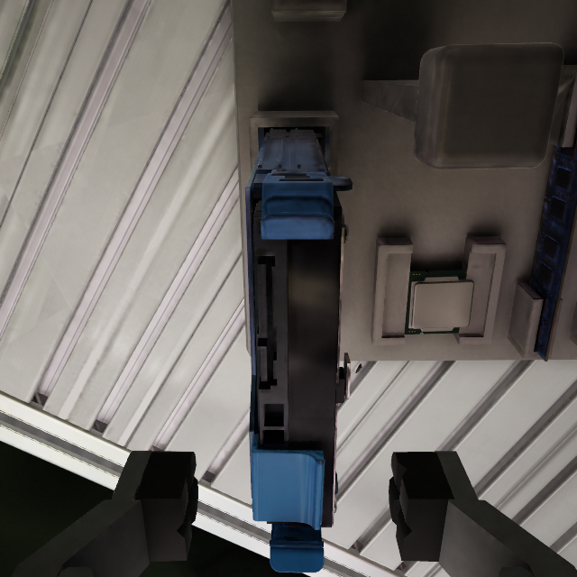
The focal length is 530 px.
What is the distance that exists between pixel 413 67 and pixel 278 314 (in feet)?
0.558

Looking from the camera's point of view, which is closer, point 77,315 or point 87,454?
point 77,315

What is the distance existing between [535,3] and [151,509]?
0.848ft

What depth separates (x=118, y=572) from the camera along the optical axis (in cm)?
10.7

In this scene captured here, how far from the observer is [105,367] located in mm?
322

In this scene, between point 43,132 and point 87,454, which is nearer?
point 43,132

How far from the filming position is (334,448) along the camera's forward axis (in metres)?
0.153

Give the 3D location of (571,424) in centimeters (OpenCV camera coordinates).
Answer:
(17.9, 8.6, 33.6)

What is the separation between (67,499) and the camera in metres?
1.408

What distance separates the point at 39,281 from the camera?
0.300m

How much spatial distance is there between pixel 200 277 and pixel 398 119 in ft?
0.440

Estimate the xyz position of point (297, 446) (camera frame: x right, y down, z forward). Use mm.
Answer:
(3, 46, 153)

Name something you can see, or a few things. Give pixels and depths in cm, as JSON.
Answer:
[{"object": "silver processor chip", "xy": [435, 306], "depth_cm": 28.4}, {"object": "blue black computer component", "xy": [298, 471], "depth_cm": 15.2}]

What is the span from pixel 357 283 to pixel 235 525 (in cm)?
20.3

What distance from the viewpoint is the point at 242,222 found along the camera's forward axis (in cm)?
28.0

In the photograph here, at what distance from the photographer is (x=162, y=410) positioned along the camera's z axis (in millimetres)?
334

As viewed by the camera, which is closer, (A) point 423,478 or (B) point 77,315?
(A) point 423,478

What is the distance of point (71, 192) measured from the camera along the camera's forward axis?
28.0 cm
